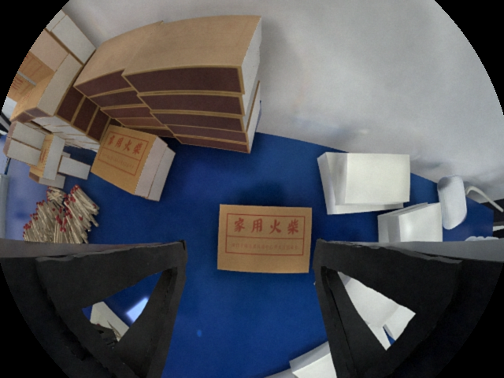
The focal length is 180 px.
width across the tan matchbox near (264, 250) - 2.0in
real distance the white tray near (384, 168) to the tan matchbox near (264, 250) - 3.2in
camera-to-white tray near (384, 168) distance - 3.3in
